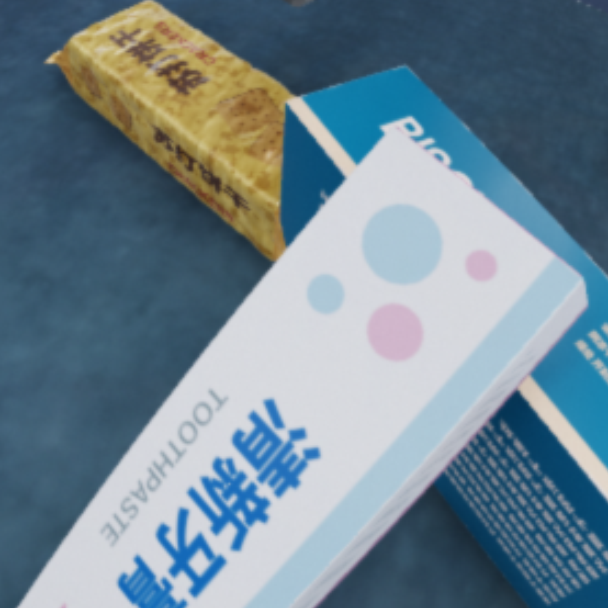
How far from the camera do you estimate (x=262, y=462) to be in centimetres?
15.4

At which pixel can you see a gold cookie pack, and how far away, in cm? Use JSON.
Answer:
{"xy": [167, 95], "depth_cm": 30.6}

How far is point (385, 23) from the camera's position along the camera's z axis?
1.344 ft

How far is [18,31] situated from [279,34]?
165 millimetres

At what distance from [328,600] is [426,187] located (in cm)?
14.9

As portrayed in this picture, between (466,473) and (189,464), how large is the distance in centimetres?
9.9

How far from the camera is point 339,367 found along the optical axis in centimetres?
14.9

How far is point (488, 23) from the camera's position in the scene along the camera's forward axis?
419mm

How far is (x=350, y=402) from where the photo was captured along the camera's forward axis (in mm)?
147

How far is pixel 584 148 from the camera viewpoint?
357 mm

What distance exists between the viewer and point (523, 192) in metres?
0.208

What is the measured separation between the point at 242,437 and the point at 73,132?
0.243 meters

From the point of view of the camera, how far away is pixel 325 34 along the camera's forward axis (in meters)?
0.399

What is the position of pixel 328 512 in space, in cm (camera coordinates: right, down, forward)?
(0.4, 4.5, 14.6)

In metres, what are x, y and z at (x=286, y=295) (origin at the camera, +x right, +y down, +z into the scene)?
(-0.004, -0.002, 0.157)
